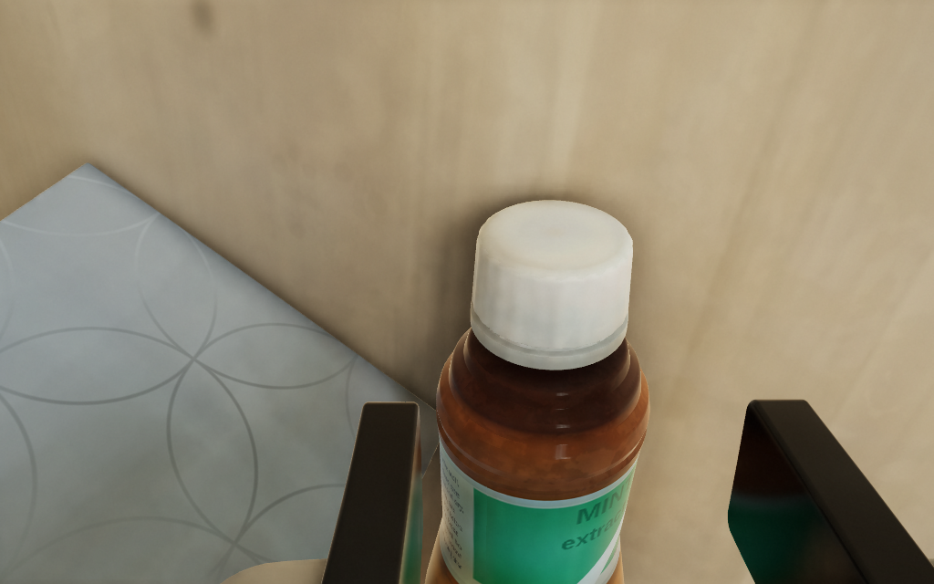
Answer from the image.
Measured from the fingertips, point x=503, y=316 is 0.035 m away.
The distance separating point x=187, y=60 from the fingertips is 0.118 m.
Moving straight along its axis, the tool tip reaches the level of point x=544, y=411 after 0.030 m.
